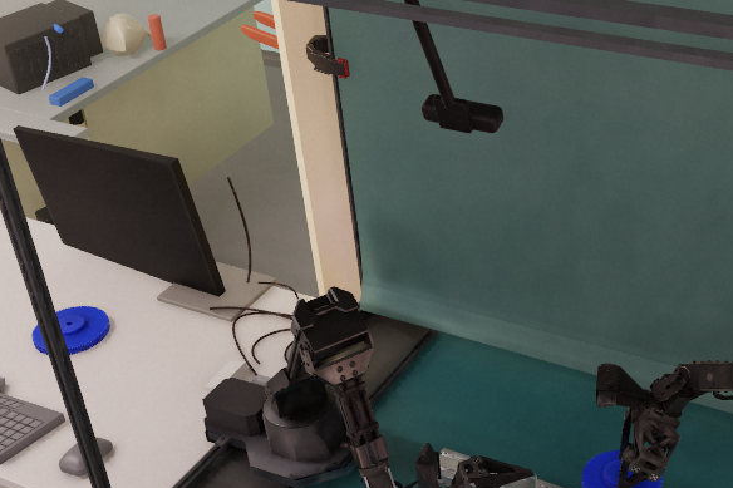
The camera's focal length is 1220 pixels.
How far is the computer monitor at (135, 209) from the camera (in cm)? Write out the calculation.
True size ≈ 60.9 cm
Endpoints: (17, 139), (268, 289)
Size in the image = sqrt((268 - 17)^2 + (289 - 139)^2) = 292 px
Depth = focal length * true size / size in the image = 1220 * 60.9 / 292 = 254.4 cm
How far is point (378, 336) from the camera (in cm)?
239.1
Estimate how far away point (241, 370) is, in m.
2.32
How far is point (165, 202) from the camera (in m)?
2.42
